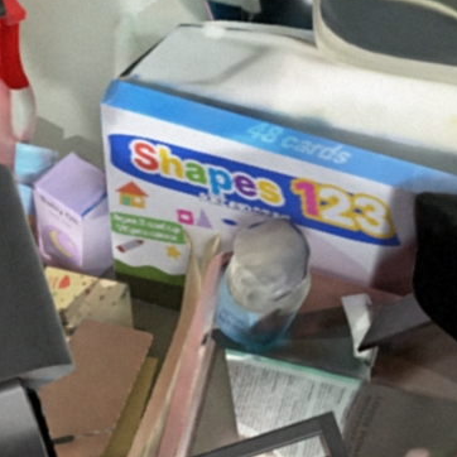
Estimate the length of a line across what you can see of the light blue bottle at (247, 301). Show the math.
Real span ≈ 5.4 cm
Edges: (218, 293), (295, 314)
Span in the image = √((295 − 218)² + (314 − 293)²) = 80 px
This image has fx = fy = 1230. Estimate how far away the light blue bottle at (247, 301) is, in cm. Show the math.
Distance from the camera = focal length × real span ÷ span in the image = 1230 × 5.4 ÷ 80 = 83.0 cm
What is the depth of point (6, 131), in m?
0.907
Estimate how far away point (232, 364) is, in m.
0.840
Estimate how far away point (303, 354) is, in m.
0.847
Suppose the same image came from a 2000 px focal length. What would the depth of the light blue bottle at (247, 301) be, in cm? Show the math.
Distance from the camera = focal length × real span ÷ span in the image = 2000 × 5.4 ÷ 80 = 135.0 cm
